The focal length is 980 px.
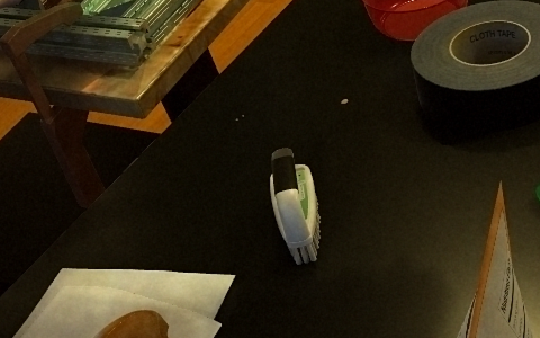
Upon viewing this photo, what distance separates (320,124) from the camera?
992 mm

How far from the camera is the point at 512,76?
0.885 m

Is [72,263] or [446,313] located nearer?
[446,313]

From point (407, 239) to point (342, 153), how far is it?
0.479 ft

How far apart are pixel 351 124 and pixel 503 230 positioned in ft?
1.361

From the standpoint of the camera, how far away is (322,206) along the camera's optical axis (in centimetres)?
89.2

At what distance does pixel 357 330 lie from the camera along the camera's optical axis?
2.508ft

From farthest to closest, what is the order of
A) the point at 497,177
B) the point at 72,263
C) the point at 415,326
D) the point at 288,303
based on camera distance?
the point at 72,263
the point at 497,177
the point at 288,303
the point at 415,326

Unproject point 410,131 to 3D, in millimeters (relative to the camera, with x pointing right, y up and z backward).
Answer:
(136, 37, -945)

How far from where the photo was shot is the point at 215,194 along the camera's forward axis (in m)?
0.948

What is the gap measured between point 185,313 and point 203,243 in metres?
0.096

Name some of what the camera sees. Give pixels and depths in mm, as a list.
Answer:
- grey tape roll (470,50): 980 mm

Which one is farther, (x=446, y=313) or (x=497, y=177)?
(x=497, y=177)

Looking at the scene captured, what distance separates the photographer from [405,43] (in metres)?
1.067

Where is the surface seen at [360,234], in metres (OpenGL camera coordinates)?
(0.079, -0.057, -0.849)

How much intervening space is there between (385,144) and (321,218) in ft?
0.361

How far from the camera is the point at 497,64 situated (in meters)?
0.904

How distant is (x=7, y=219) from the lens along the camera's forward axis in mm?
1908
